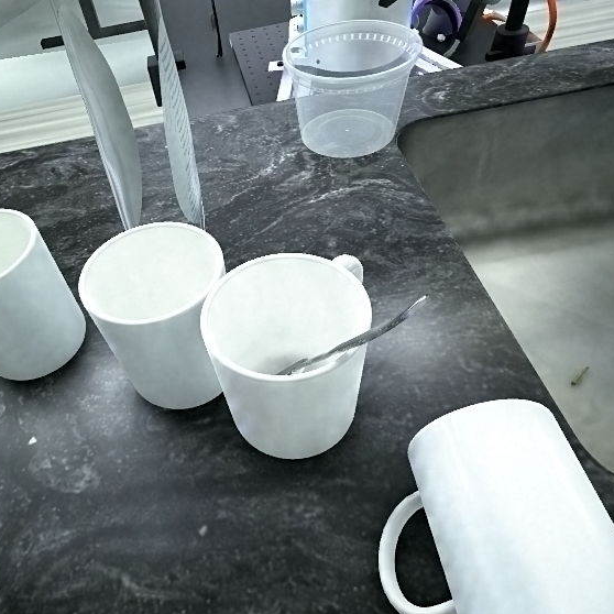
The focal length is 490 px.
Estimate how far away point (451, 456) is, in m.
0.207
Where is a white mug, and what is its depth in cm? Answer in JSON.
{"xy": [521, 521], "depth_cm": 18.0}
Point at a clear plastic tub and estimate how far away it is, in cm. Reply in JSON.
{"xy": [352, 120], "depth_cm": 41.6}
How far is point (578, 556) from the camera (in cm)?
17.0
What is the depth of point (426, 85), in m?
0.514
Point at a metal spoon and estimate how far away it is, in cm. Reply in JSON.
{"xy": [392, 324], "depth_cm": 15.2}
